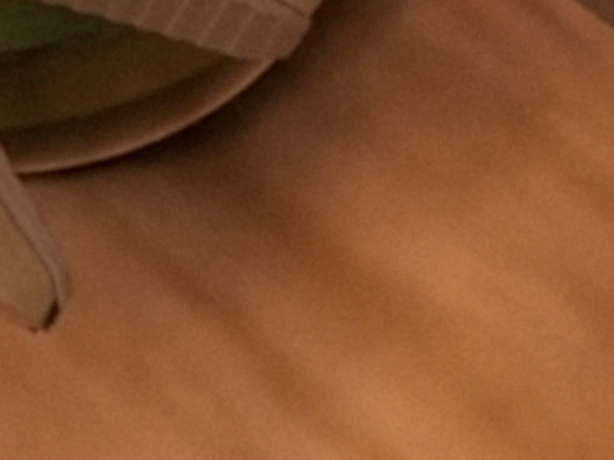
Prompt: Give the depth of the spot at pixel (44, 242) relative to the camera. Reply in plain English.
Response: I'd estimate 64.8 centimetres.

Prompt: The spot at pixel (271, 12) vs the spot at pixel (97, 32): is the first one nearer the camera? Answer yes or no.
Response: Yes.

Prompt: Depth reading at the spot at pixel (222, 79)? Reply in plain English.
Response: Around 85.2 centimetres.

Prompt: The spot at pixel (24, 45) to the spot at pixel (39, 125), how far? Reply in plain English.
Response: Around 7.7 centimetres, point to point.

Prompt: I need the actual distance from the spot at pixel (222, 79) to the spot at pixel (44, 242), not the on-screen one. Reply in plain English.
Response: Estimated: 21.0 centimetres.

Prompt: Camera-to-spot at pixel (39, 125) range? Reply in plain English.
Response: About 83.5 centimetres.

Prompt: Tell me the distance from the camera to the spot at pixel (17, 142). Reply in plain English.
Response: 84.1 centimetres or so.

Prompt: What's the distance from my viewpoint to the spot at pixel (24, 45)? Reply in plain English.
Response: Around 90.7 centimetres.

